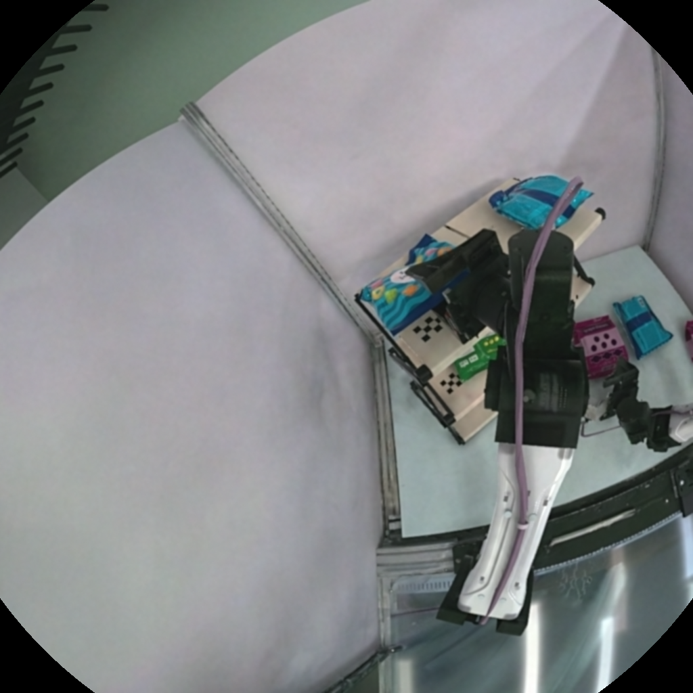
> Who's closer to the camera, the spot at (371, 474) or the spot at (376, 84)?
spot at (376, 84)
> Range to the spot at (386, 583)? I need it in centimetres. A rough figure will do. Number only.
60
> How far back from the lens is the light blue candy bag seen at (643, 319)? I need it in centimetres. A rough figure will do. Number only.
55
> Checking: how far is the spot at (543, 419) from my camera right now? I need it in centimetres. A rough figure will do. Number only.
17
